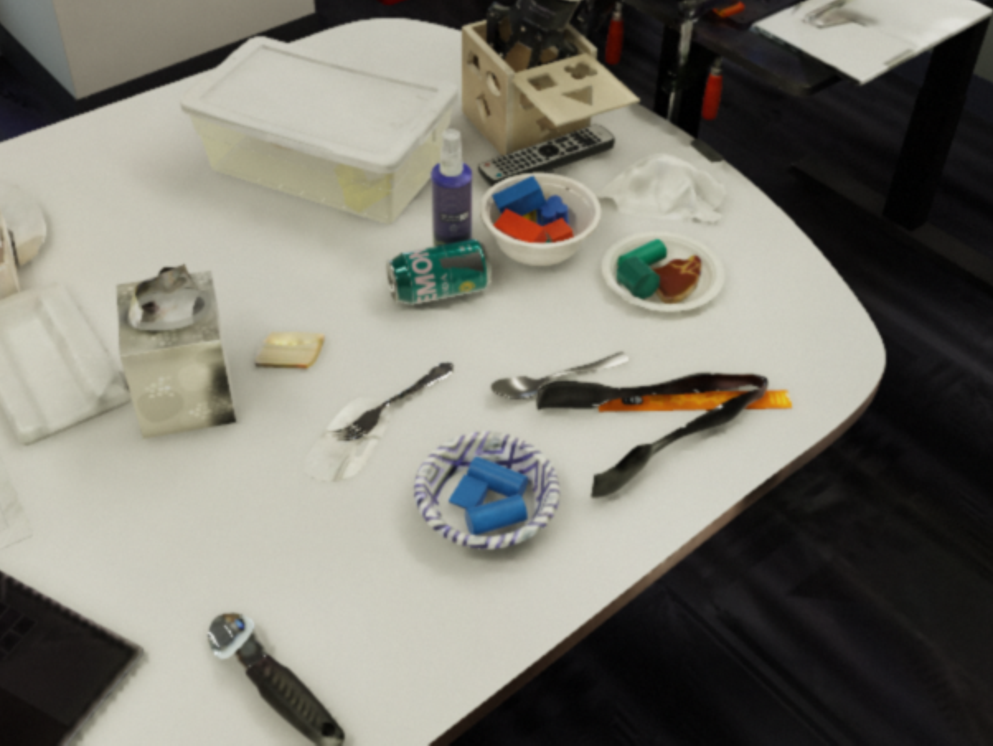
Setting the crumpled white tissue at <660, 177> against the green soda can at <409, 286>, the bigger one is the crumpled white tissue.
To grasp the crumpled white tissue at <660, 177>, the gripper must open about nine centimetres.
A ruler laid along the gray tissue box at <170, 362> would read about eighteen centimetres.
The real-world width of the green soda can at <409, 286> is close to seven centimetres.
